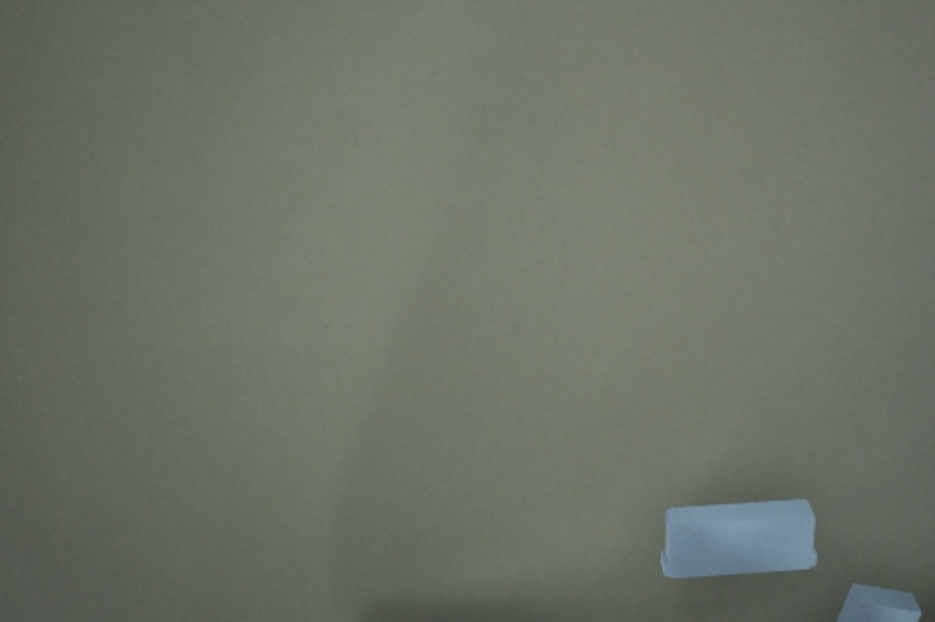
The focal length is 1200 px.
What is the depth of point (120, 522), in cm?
11.0
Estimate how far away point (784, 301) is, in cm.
10.5
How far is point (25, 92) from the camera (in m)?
0.094
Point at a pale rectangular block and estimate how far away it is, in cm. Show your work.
Position in the image: (688, 550)
Opposite edges: (666, 543), (813, 533)
Apparent size = √((813 − 666)² + (543 − 533)²) = 147 px
Actual size ≈ 1.4 cm
Distance from the camera = focal length × actual size ÷ apparent size = 1200 × 1.4 ÷ 147 = 11.4 cm
